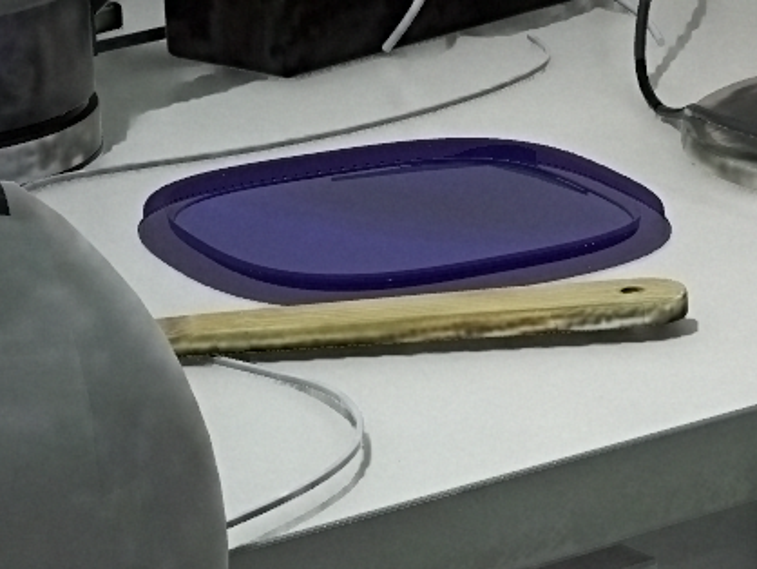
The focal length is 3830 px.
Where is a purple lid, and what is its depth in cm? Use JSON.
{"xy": [408, 225], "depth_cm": 134.0}
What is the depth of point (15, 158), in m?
1.40
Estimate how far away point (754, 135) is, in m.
1.38
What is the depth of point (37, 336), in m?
0.47
